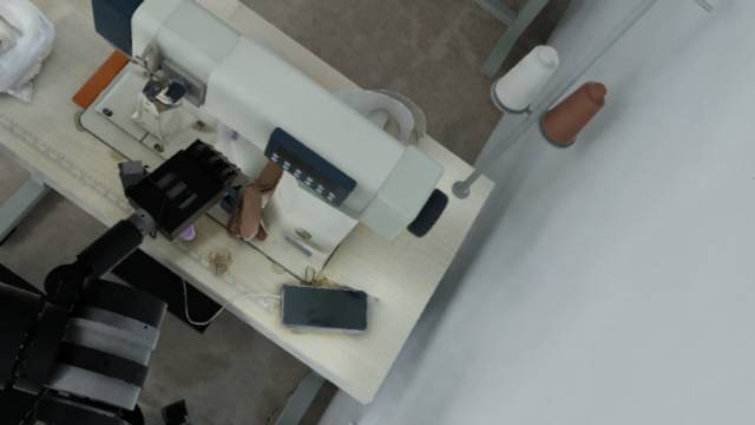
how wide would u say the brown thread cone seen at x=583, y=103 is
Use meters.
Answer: 0.06 m
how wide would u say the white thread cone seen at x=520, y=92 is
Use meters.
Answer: 0.06 m
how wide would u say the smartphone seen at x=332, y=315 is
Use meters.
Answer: 0.08 m
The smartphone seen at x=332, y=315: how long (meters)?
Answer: 0.16 m
